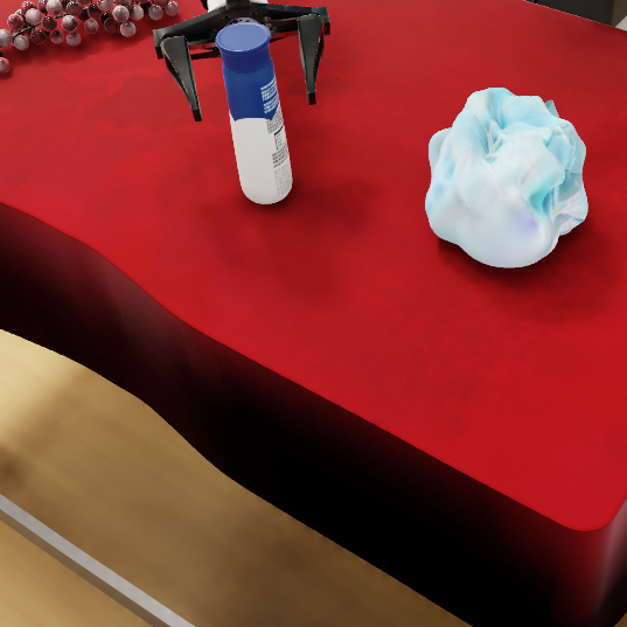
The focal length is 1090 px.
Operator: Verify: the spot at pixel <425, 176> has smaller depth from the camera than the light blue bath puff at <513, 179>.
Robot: no
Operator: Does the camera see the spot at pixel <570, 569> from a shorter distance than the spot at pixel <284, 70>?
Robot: yes
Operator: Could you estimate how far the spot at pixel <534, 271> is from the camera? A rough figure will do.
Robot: 0.96 m
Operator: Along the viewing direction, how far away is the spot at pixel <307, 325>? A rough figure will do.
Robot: 0.94 m
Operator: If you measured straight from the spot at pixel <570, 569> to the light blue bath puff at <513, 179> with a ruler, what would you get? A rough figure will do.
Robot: 0.32 m
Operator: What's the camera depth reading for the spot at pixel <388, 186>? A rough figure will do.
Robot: 1.06 m
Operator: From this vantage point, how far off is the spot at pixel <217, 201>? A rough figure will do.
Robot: 1.07 m
